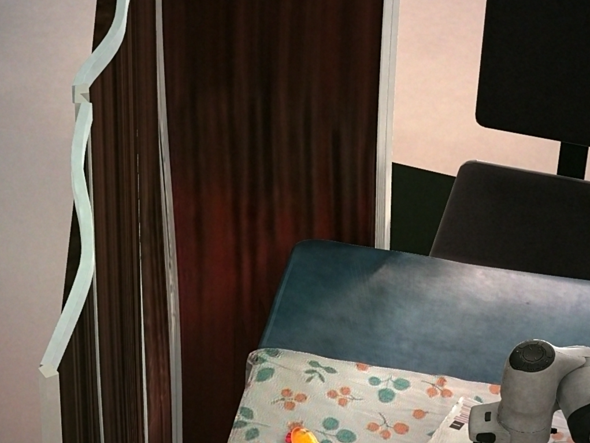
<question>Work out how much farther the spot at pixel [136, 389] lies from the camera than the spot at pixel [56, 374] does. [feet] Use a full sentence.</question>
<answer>Taking the spot at pixel [56, 374] as the reference, the spot at pixel [136, 389] is farther away by 3.7 ft.</answer>
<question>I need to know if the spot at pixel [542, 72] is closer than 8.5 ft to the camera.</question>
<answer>No.</answer>
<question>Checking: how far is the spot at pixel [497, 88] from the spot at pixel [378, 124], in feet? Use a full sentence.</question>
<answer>The vector from the spot at pixel [497, 88] to the spot at pixel [378, 124] has a length of 2.1 ft.</answer>
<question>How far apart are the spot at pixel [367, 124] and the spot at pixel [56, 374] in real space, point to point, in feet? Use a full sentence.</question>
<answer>The spot at pixel [367, 124] and the spot at pixel [56, 374] are 5.8 ft apart.</answer>
